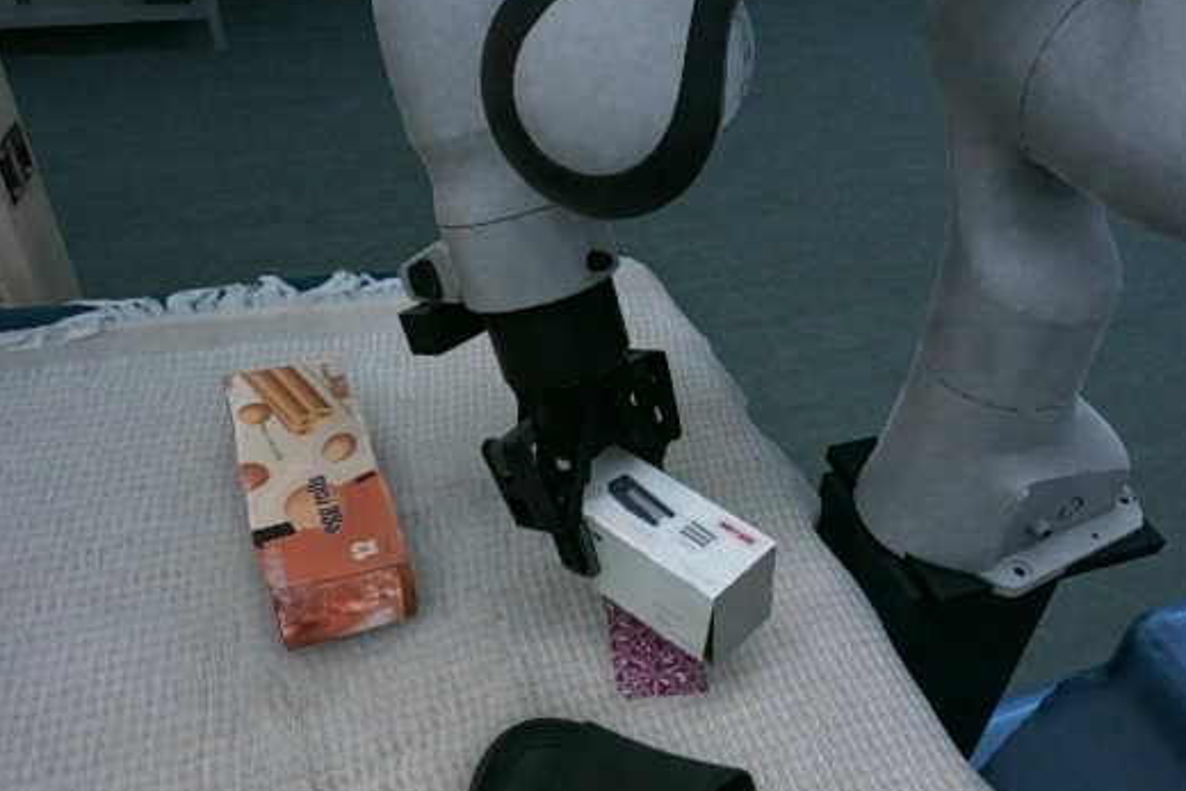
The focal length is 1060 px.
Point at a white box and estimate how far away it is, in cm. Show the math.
Pixel: (680, 534)
Edges: (629, 612), (706, 501)
Size in pixels = sqrt((706 - 629)**2 + (612 - 501)**2) = 135 px
Physical size ~ 8.1 cm
Depth = focal length * physical size / size in pixels = 1060 * 8.1 / 135 = 63.6 cm
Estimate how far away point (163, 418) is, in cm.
81.3
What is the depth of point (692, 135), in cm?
42.0
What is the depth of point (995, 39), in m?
0.575
